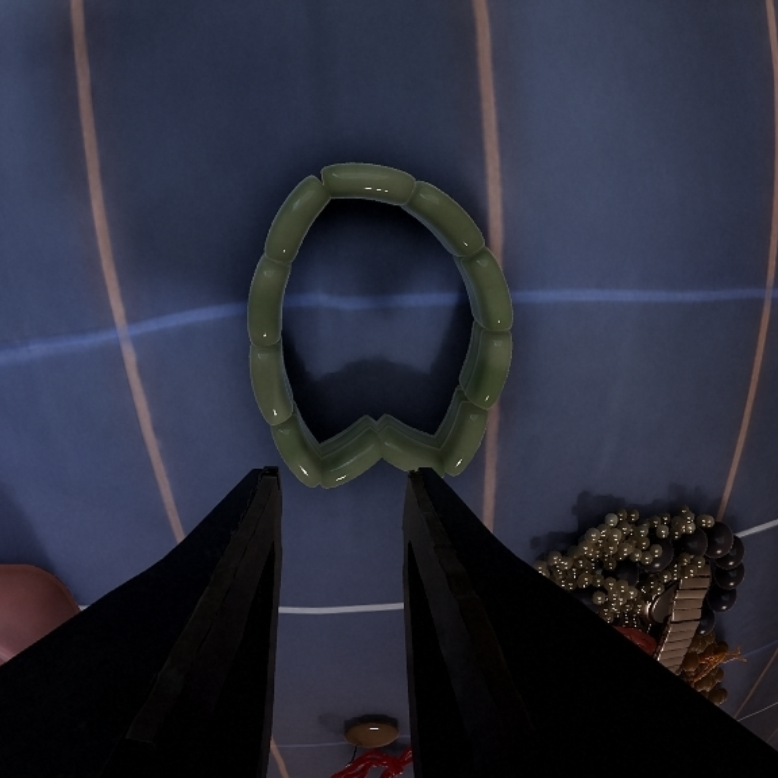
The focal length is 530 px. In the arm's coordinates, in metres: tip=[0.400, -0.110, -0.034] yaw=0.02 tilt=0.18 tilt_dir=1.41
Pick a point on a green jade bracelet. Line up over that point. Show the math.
Green jade bracelet: at (292, 428)
Spot straight below the gripper: (340, 409)
Offset right in the picture ≈ -0.011 m
Offset up in the picture ≈ 0.005 m, ignoring height (the point only appears below the landing spot because of the viewpoint)
Picture right, in the arm's axes = (cos(yaw), sin(yaw)) = (cos(0.02), sin(0.02)) = (1.000, 0.020)
Picture up, in the arm's axes = (-sin(yaw), cos(yaw)) = (-0.020, 1.000)
Move = offset right · picture right + offset up · picture up = -0.011 · (1.000, 0.020) + 0.005 · (-0.020, 1.000) = (-0.011, 0.005) m
Goal = tip + move = (0.400, -0.110) + (-0.011, 0.005) = (0.389, -0.105) m
Length of the move = √((-0.011)² + 0.005²) = 0.012 m
Lined up to begin with (within 0.02 m)? 0.012 < 0.02, so yes
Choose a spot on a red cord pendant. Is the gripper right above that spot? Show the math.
Red cord pendant: at (369, 734)
Spot straight below the gripper: (340, 409)
Offset right in the picture ≈ 0.012 m
Offset up in the picture ≈ -0.151 m
Picture right, in the arm's axes = (cos(yaw), sin(yaw)) = (cos(0.02), sin(0.02)) = (1.000, 0.020)
Picture up, in the arm's axes = (-sin(yaw), cos(yaw)) = (-0.020, 1.000)
Move = offset right · picture right + offset up · picture up = 0.012 · (1.000, 0.020) + (-0.151) · (-0.020, 1.000) = (0.015, -0.151) m
Goal = tip + move = (0.400, -0.110) + (0.015, -0.151) = (0.415, -0.261) m
Length of the move = √(0.015² + (-0.151)²) = 0.152 m
Lined up (within 0.02 m)? 0.152 ≥ 0.02, so no
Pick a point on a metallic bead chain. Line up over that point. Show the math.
Metallic bead chain: at (573, 558)
Spot straight below the gripper: (340, 409)
Offset right in the picture ≈ 0.073 m
Offset up in the picture ≈ -0.049 m
Picture right, in the arm's axes = (cos(yaw), sin(yaw)) = (cos(0.02), sin(0.02)) = (1.000, 0.020)
Picture up, in the arm's axes = (-sin(yaw), cos(yaw)) = (-0.020, 1.000)
Move = offset right · picture right + offset up · picture up = 0.073 · (1.000, 0.020) + (-0.049) · (-0.020, 1.000) = (0.074, -0.048) m
Goal = tip + move = (0.400, -0.110) + (0.074, -0.048) = (0.474, -0.158) m
Length of the move = √(0.074² + (-0.048)²) = 0.088 m
Lined up to begin with (within 0.02 m)? 0.088 ≥ 0.02, so no
